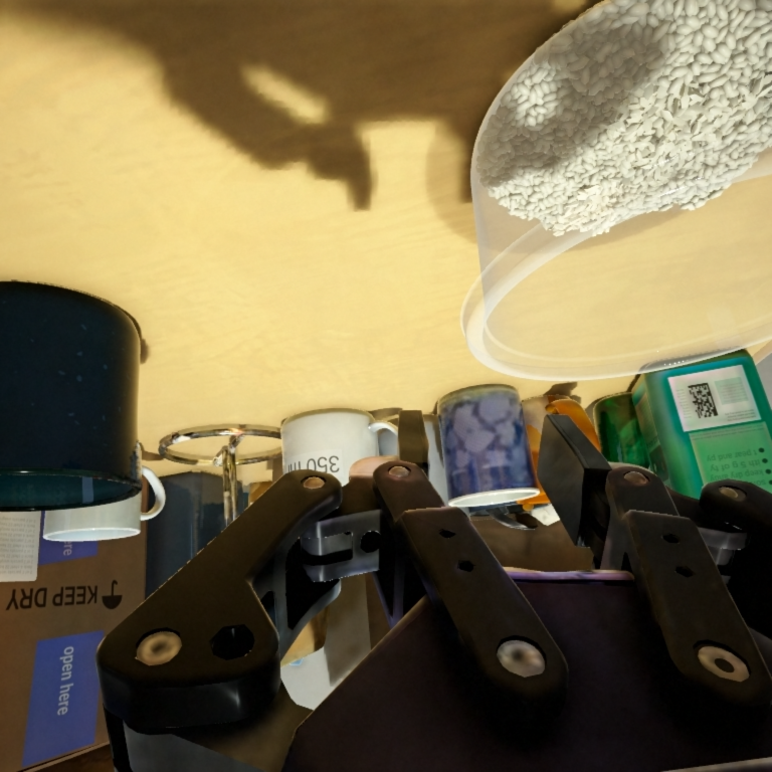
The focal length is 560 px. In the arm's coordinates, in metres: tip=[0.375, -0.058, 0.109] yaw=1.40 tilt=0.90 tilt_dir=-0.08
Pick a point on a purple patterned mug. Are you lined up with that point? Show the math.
Purple patterned mug: pixel (481, 449)
Spot straight below the gripper: (430, 146)
Gap right in the image ≈ 0.062 m
Gap up in the image ≈ -0.285 m
Image right, in the arm's axes = (cos(yaw), sin(yaw)) = (cos(1.40), sin(1.40)) = (0.170, 0.985)
Image up, in the arm's axes = (-sin(yaw), cos(yaw)) = (-0.985, 0.170)
Move = gap right × image right + gap up × image up = 0.062 × (0.170, 0.985) + (-0.285) × (-0.985, 0.170) = (0.291, 0.013) m
Goal = tip + move = (0.375, -0.058) + (0.291, 0.013) = (0.666, -0.045) m
Length of the move = √(0.291² + 0.013²) = 0.291 m
Lined up (within 0.02 m)? 0.291 ≥ 0.02, so no
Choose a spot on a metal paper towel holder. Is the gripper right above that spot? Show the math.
Metal paper towel holder: pixel (226, 469)
Spot straight below the gripper: (430, 146)
Gap right in the image ≈ -0.176 m
Gap up in the image ≈ -0.402 m
Image right, in the arm's axes = (cos(yaw), sin(yaw)) = (cos(1.40), sin(1.40)) = (0.170, 0.985)
Image up, in the arm's axes = (-sin(yaw), cos(yaw)) = (-0.985, 0.170)
Move = gap right × image right + gap up × image up = -0.176 × (0.170, 0.985) + (-0.402) × (-0.985, 0.170) = (0.366, -0.242) m
Goal = tip + move = (0.375, -0.058) + (0.366, -0.242) = (0.741, -0.300) m
Length of the move = √(0.366² + (-0.242)²) = 0.439 m
Lined up (within 0.02 m)? 0.439 ≥ 0.02, so no
